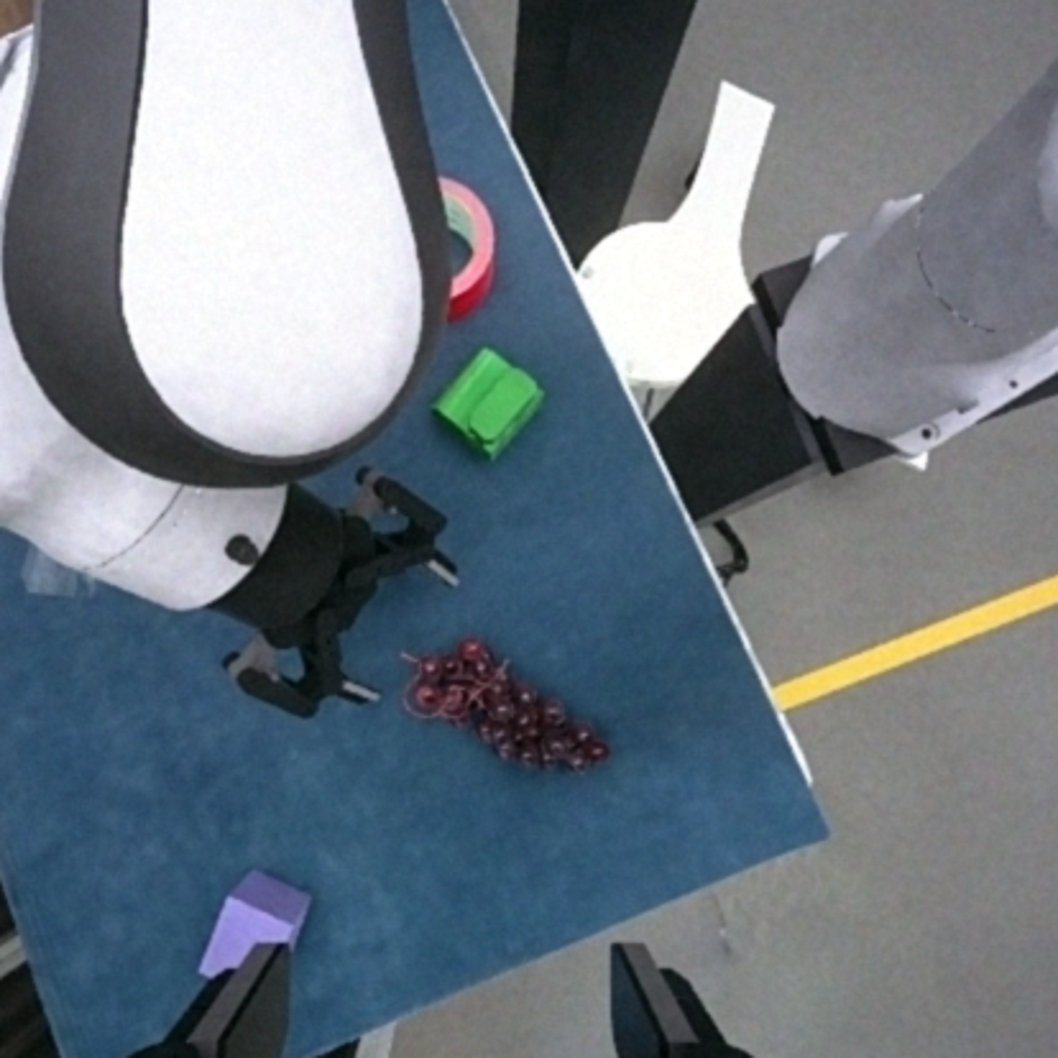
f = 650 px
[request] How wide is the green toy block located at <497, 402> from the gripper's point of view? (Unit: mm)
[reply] around 63 mm
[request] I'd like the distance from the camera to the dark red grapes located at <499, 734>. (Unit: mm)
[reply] around 467 mm
